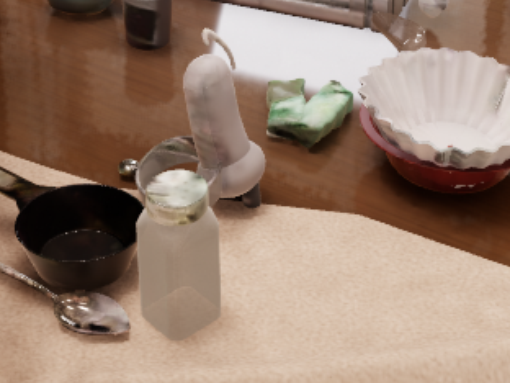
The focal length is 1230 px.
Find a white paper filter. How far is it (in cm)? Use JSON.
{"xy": [411, 89], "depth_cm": 104.5}
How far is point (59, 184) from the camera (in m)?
0.978
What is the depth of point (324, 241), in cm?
92.1
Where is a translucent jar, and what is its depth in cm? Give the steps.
Pixel: (165, 254)
Edge pixels: (174, 170), (182, 340)
Size in pixels = √((182 - 174)² + (340 - 170)²) = 170 px
Physical size ≈ 11.5 cm
Distance = focal length · physical size / size in pixels = 1230 · 11.5 / 170 = 83.2 cm
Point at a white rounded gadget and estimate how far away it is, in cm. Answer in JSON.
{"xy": [213, 84], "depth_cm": 91.1}
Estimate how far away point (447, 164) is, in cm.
94.1
